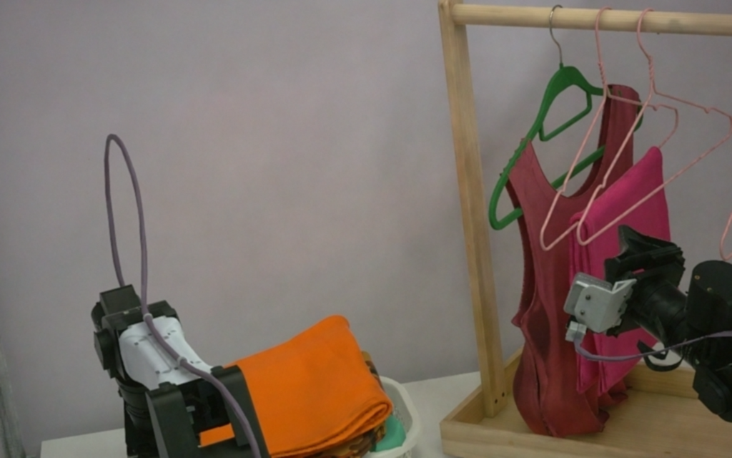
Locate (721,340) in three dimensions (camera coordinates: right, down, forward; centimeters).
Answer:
(37.0, 11.6, 214.6)

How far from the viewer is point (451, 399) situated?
9.276 ft

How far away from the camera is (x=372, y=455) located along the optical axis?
251.3 centimetres

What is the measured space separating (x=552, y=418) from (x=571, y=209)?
27.9 centimetres

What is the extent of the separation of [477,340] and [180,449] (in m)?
0.873

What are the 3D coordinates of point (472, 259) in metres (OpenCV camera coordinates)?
(0.137, 0.039, 2.662)

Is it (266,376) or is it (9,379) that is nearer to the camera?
(266,376)

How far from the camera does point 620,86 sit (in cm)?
264.7

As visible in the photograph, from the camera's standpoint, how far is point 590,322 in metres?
2.199

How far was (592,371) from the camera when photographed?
8.258 ft

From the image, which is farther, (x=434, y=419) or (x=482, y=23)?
(x=434, y=419)

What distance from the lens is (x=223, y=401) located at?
6.376 feet

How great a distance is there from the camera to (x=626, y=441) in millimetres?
2639

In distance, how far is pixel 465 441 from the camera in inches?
104.49

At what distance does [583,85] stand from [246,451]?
83.6cm

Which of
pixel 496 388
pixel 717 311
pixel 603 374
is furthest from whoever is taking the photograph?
pixel 496 388

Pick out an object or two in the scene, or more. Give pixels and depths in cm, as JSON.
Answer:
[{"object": "green cloth", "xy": [395, 427], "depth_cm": 253.0}, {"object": "pink hanger", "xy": [651, 67], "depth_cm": 244.2}, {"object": "green hanger", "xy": [567, 79], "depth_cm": 251.4}]

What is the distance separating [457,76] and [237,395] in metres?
0.779
